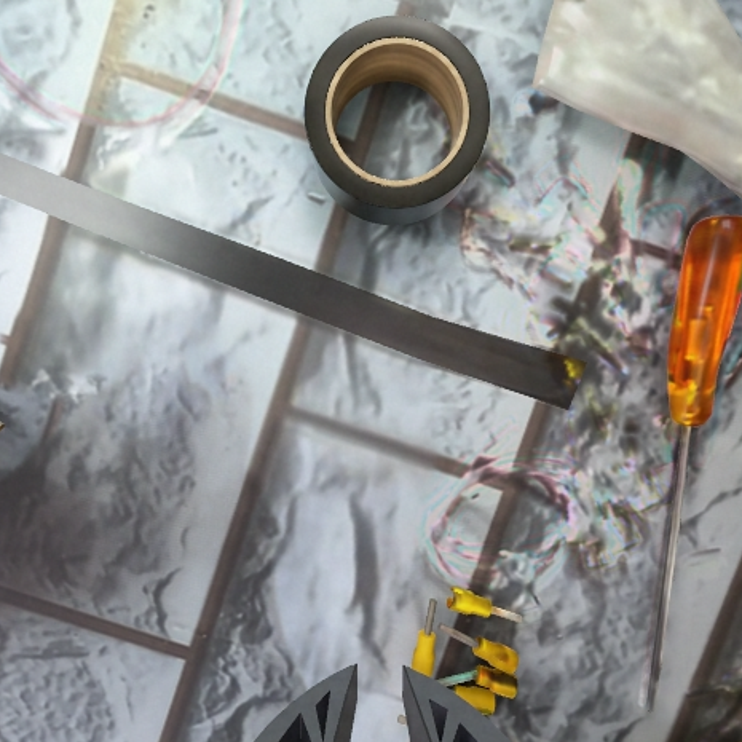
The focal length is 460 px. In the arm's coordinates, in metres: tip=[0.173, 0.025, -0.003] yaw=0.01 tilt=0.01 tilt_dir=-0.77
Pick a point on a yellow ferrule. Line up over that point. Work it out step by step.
Yellow ferrule: at (506, 686)
Where the gripper would land: (375, 638)
Gap right in the image: about 0.046 m
Gap up in the image: about -0.012 m
Image right, in the arm's axes = (cos(yaw), sin(yaw)) = (cos(0.01), sin(0.01)) = (1.000, 0.010)
Image up, in the arm's axes = (-sin(yaw), cos(yaw)) = (-0.010, 1.000)
Move = gap right * image right + gap up * image up = 0.046 * (1.000, 0.010) + (-0.012) * (-0.010, 1.000) = (0.046, -0.012) m
Goal = tip + move = (0.173, 0.025) + (0.046, -0.012) = (0.219, 0.013) m
Distance to move = sqrt(0.046^2 + (-0.012)^2) = 0.048 m
Lined up to begin with (within 0.02 m)? 0.048 >= 0.02, so no
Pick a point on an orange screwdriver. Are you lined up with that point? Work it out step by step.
Orange screwdriver: at (712, 318)
Where the gripper would land: (375, 638)
Gap right in the image: about 0.106 m
Gap up in the image: about 0.118 m
Image right, in the arm's axes = (cos(yaw), sin(yaw)) = (cos(0.01), sin(0.01)) = (1.000, 0.010)
Image up, in the arm's axes = (-sin(yaw), cos(yaw)) = (-0.010, 1.000)
Move = gap right * image right + gap up * image up = 0.106 * (1.000, 0.010) + 0.118 * (-0.010, 1.000) = (0.105, 0.119) m
Goal = tip + move = (0.173, 0.025) + (0.105, 0.119) = (0.278, 0.144) m
Distance to move = sqrt(0.105^2 + 0.119^2) = 0.159 m
Lined up (within 0.02 m)? 0.159 >= 0.02, so no
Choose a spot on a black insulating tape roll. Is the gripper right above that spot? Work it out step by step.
Black insulating tape roll: at (444, 59)
Where the gripper would land: (375, 638)
Gap right in the image: about 0.018 m
Gap up in the image: about 0.195 m
Image right, in the arm's axes = (cos(yaw), sin(yaw)) = (cos(0.01), sin(0.01)) = (1.000, 0.010)
Image up, in the arm's axes = (-sin(yaw), cos(yaw)) = (-0.010, 1.000)
Move = gap right * image right + gap up * image up = 0.018 * (1.000, 0.010) + 0.195 * (-0.010, 1.000) = (0.016, 0.195) m
Goal = tip + move = (0.173, 0.025) + (0.016, 0.195) = (0.189, 0.220) m
Distance to move = sqrt(0.016^2 + 0.195^2) = 0.196 m
Lined up (within 0.02 m)? 0.196 >= 0.02, so no
